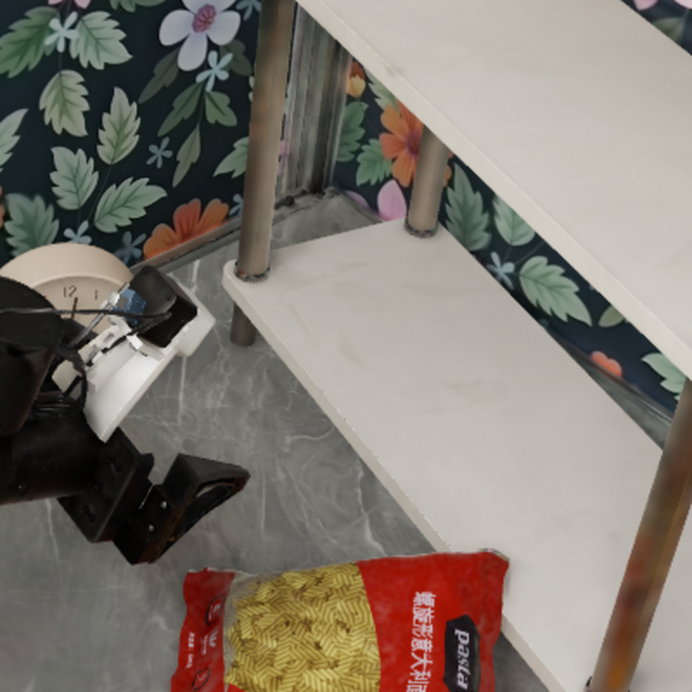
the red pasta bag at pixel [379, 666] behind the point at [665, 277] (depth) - 146 mm
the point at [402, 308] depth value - 1358 mm
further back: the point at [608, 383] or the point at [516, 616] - the point at [608, 383]
